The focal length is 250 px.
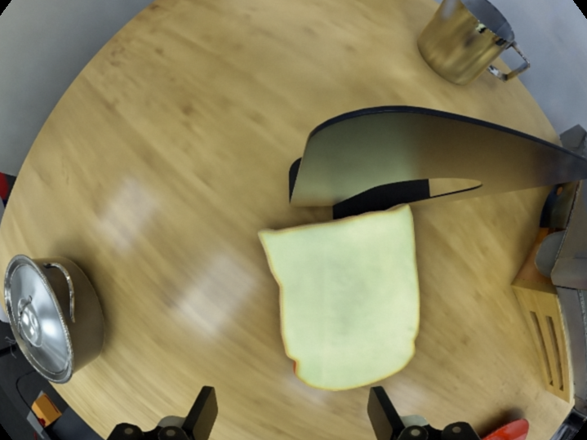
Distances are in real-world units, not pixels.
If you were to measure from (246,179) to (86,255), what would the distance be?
17.2cm

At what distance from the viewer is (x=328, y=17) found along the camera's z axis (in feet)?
0.629

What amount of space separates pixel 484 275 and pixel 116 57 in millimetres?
454

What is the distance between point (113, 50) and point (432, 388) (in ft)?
1.668

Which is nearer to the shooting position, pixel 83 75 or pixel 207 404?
pixel 207 404

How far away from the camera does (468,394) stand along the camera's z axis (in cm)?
17.9

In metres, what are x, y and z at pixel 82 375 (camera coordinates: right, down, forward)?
(-0.241, 0.179, 0.164)

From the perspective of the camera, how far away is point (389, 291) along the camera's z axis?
0.514 ft

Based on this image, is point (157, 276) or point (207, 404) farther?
point (157, 276)

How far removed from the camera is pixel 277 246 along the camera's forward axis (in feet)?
0.513

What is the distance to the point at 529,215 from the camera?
0.625 feet

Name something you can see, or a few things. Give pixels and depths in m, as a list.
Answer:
- silver pot lid (26, 283): 0.114 m
- black bookend (351, 174): 0.070 m
- small metal pot (60, 277): 0.134 m
- bread slice (369, 279): 0.157 m
- metal milk pitcher (470, 47): 0.138 m

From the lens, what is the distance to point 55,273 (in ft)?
0.432

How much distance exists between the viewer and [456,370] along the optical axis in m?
0.180

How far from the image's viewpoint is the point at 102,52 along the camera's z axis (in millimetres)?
182

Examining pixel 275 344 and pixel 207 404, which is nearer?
pixel 207 404

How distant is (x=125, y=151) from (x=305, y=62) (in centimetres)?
18.0

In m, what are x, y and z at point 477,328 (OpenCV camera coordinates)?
(0.186, 0.110, 0.182)
